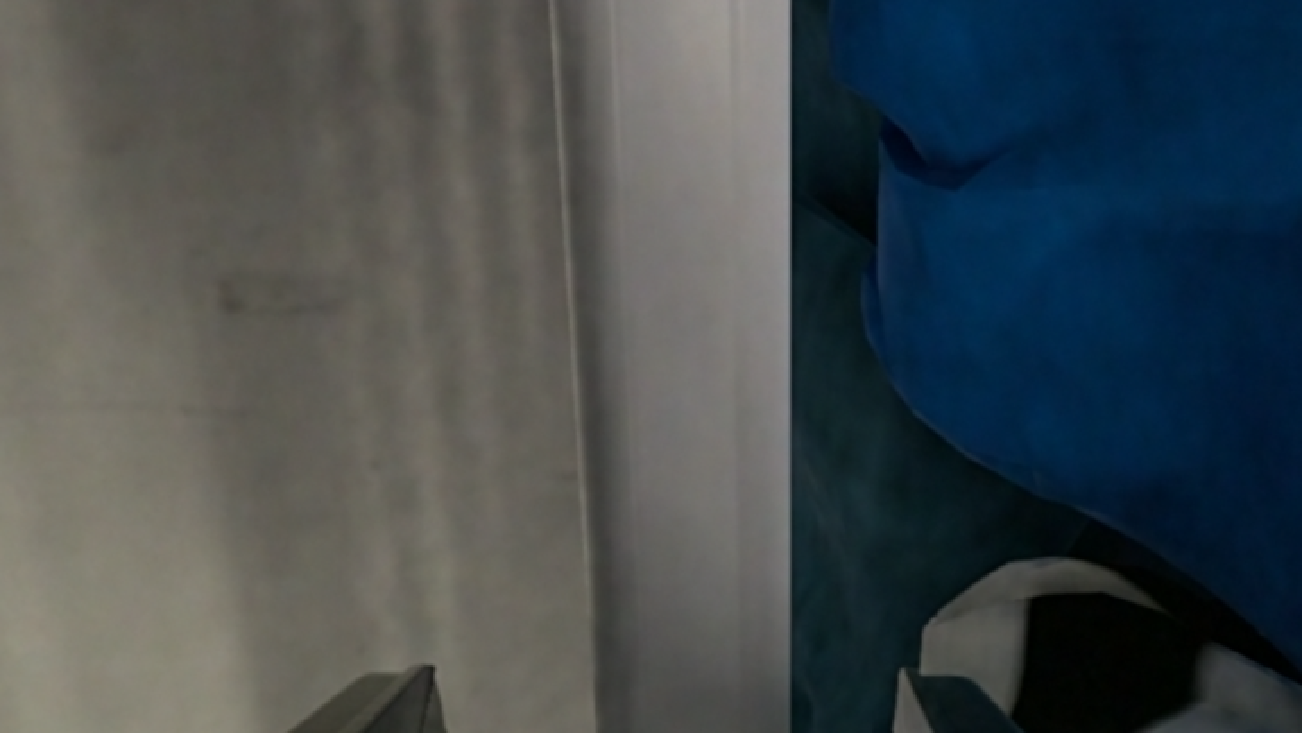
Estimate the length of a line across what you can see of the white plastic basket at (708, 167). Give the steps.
Real size ≈ 1.3 cm
Edges: (571, 341), (789, 339)
Size in the image = √((789 - 571)² + (341 - 339)²) = 218 px
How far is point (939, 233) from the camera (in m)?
0.130
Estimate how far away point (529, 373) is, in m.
0.229
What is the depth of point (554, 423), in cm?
23.3
